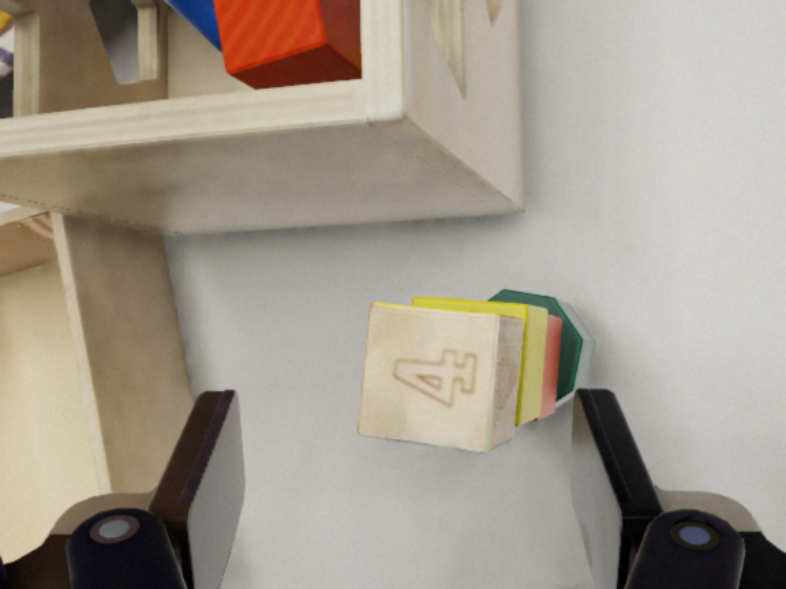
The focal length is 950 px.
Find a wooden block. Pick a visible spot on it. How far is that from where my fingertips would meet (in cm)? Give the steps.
Where the fingertips would meet: at (408, 429), depth: about 16.7 cm
Wooden block: at (474, 387), depth: about 19.9 cm
Forward = object depth - fingertip depth = 19.9 - 16.7 = 3.2 cm
Right of the fingertips: about 1.3 cm
Down from the fingertips: about -0.4 cm
Straight-line distance = sqrt(forward^2 + right^2 + down^2) = sqrt(3.2^2 + 1.3^2 + (-0.4)^2) = 3.5 cm
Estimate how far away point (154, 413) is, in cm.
33.0
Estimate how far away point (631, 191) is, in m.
0.316
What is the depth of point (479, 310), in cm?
22.9
